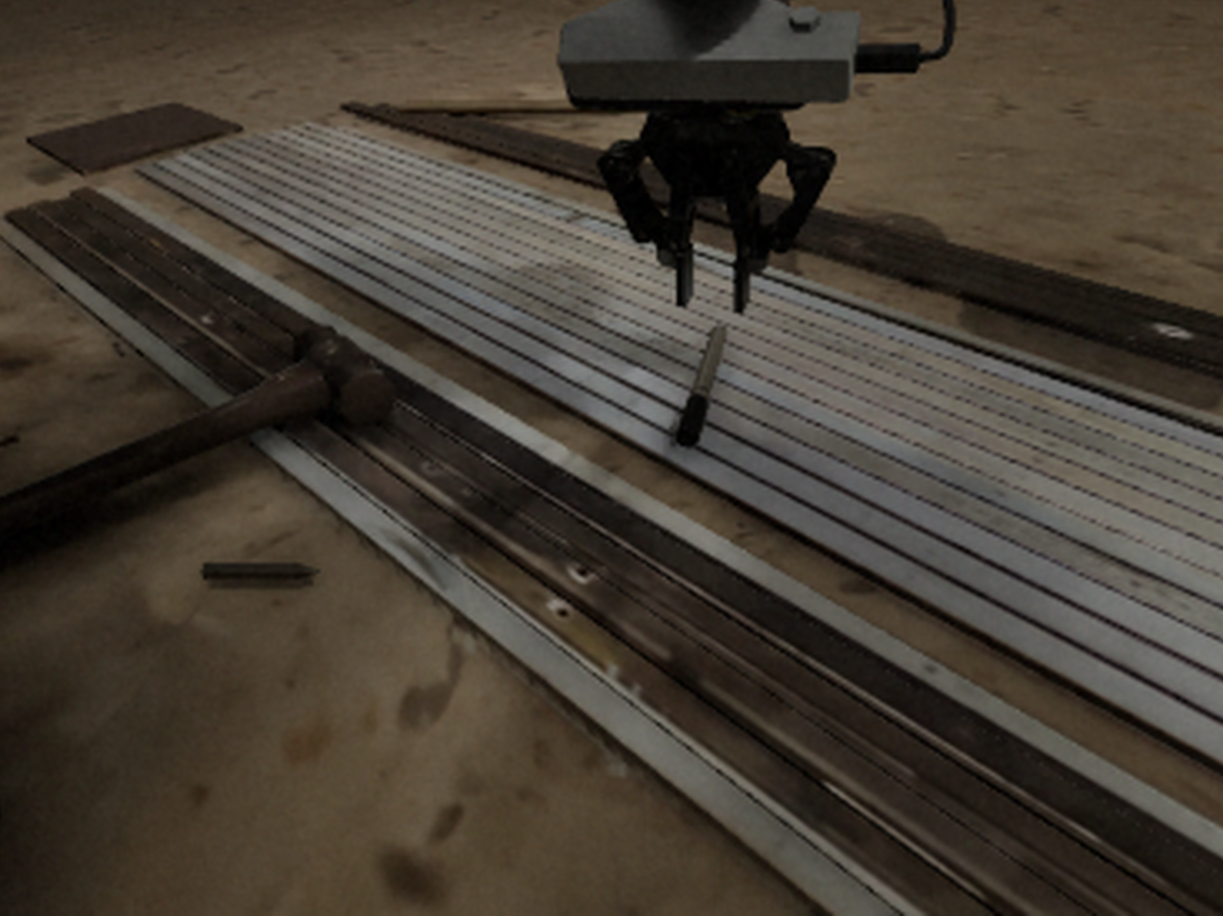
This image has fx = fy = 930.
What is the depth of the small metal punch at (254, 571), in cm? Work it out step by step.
Actual size ≈ 6.6 cm
Edges: (199, 571), (319, 571)
Size in the image = 319 - 199 = 120 px
Depth = focal length · actual size / size in the image = 930 · 6.6 / 120 = 51.1 cm
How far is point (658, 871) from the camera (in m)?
0.361
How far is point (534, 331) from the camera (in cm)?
70.6
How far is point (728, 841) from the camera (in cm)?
36.9
